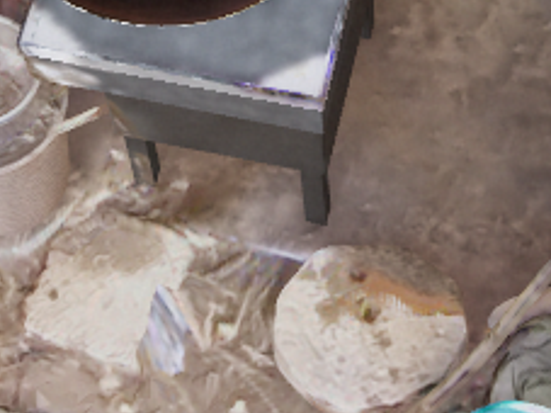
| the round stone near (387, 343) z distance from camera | 4.8 m |
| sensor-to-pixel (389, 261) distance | 4.8 m |
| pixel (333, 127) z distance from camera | 4.6 m |
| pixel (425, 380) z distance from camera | 4.7 m |
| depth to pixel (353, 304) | 4.8 m |
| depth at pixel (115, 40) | 4.2 m |
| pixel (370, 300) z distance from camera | 4.8 m |
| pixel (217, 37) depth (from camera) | 4.2 m |
